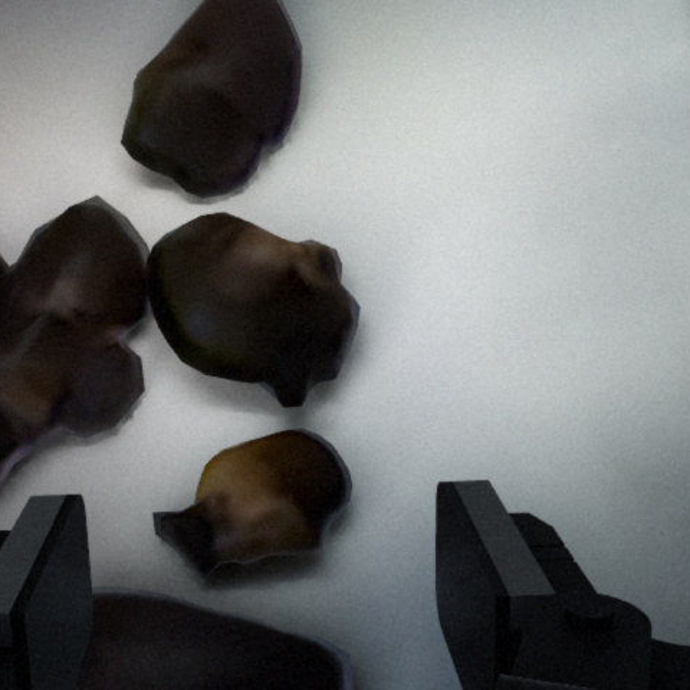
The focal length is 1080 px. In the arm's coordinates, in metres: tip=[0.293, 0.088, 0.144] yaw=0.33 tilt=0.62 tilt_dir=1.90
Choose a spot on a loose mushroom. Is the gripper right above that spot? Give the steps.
Loose mushroom: at (281, 518)
Spot straight below the gripper: (265, 612)
Gap right in the image ≈ 0.003 m
Gap up in the image ≈ 0.015 m
Image right, in the arm's axes = (cos(yaw), sin(yaw)) = (cos(0.33), sin(0.33)) = (0.946, 0.324)
Image up, in the arm's axes = (-sin(yaw), cos(yaw)) = (-0.324, 0.946)
Move = gap right · image right + gap up · image up = 0.003 · (0.946, 0.324) + 0.015 · (-0.324, 0.946) = (-0.002, 0.015) m
Target = tip + move = (0.293, 0.088) + (-0.002, 0.015) = (0.291, 0.103) m
Length of the move = √((-0.002)² + 0.015²) = 0.015 m
Lined up (within 0.02 m)? 0.015 < 0.02, so yes
